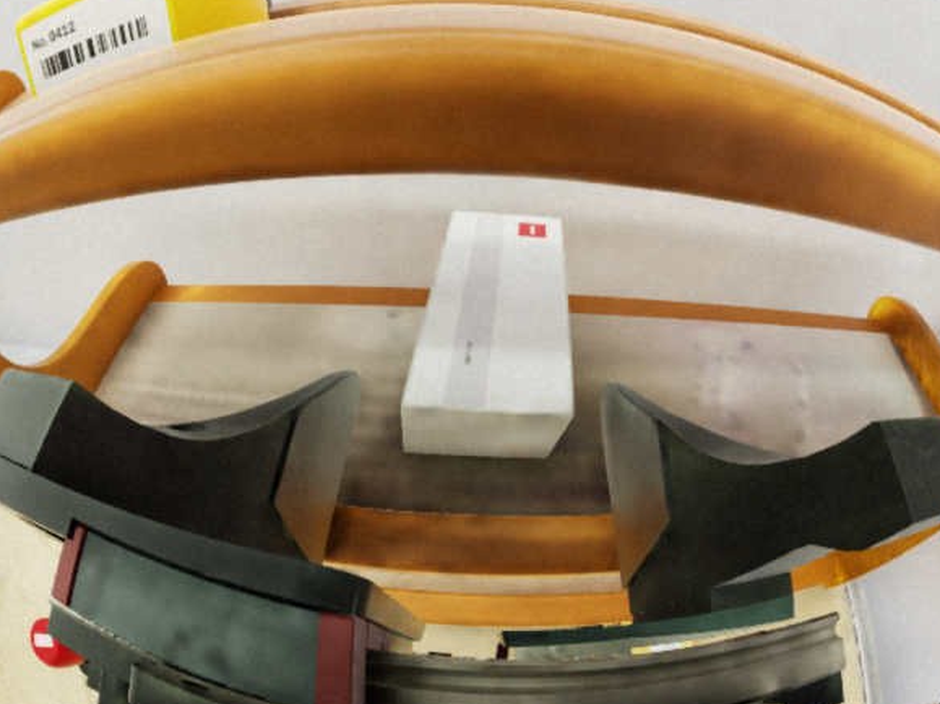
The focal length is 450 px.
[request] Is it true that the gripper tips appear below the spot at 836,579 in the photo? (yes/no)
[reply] no
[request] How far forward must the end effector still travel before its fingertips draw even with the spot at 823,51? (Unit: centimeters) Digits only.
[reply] 15.2
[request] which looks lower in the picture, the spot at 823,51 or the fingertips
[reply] the fingertips
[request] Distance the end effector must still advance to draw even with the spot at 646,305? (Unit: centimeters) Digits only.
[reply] 7.3
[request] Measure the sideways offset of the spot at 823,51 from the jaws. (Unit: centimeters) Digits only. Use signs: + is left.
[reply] -18.5
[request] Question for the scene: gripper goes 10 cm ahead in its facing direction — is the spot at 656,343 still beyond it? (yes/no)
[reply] no
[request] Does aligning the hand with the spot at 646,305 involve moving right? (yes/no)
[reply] yes
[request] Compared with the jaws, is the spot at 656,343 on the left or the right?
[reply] right
